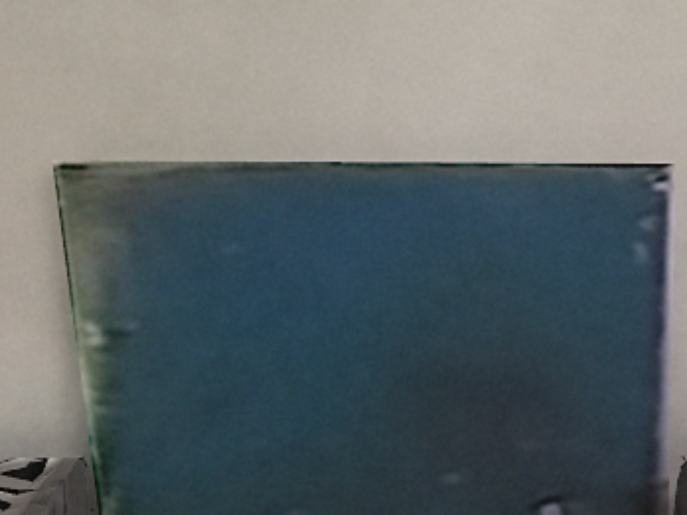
<question>Can you tell how far the point at (433, 42) is from the camera?</question>
<answer>14.0 centimetres</answer>
<question>What's the distance from my viewpoint to the dark blue scraper @ (334, 508)?</question>
<answer>11.5 centimetres</answer>
<question>Give me the depth of the point at (468, 93).</question>
<answer>13.7 centimetres</answer>
